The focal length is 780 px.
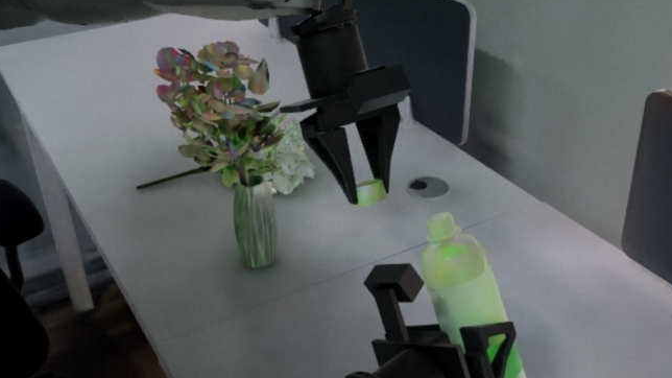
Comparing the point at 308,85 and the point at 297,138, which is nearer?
the point at 308,85

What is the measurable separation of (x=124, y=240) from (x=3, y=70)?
2.590 ft

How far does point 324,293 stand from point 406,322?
11.8cm

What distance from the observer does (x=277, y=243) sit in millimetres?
1103

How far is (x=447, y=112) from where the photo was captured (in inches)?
51.27

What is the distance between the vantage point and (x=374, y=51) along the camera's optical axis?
146.0cm

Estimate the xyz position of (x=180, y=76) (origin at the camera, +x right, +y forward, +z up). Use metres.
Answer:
(-0.176, 0.884, 0.126)

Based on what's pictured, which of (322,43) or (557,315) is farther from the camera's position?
(557,315)

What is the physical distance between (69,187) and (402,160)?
541 mm

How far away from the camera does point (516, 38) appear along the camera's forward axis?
1.365m

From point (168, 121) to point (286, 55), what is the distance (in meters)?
0.382

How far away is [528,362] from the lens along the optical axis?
88.0cm

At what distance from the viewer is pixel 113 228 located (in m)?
1.152

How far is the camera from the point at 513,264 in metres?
1.041

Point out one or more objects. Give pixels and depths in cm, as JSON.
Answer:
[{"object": "light green ribbed vase", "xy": [250, 212], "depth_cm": 100.7}, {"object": "grey grommet cap", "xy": [435, 189], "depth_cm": 121.4}]

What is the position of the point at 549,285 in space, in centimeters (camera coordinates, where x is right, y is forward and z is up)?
(27.7, 100.0, -12.5)

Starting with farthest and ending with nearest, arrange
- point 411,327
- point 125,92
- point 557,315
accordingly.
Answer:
point 125,92 → point 557,315 → point 411,327

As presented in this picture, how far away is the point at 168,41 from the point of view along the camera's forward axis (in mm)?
1839
